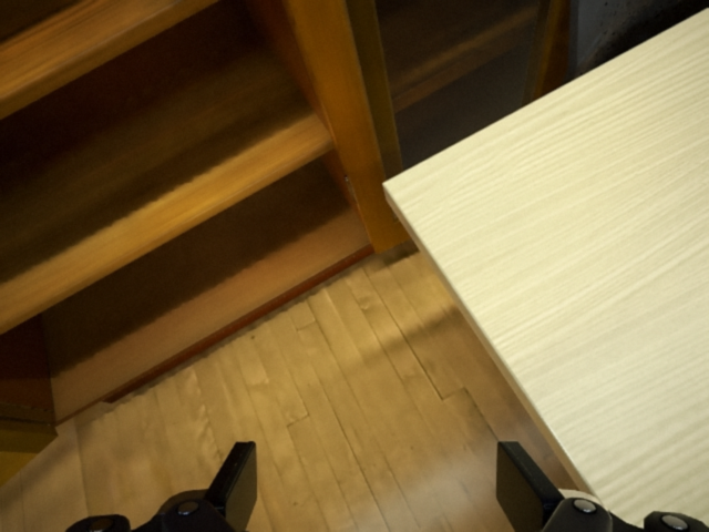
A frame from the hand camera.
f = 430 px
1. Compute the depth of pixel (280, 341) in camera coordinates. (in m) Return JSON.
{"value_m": 1.12}
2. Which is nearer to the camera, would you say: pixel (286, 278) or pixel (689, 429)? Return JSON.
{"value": "pixel (689, 429)"}
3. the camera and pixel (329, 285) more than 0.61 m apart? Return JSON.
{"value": true}
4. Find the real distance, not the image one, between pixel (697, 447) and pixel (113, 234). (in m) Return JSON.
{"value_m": 0.85}
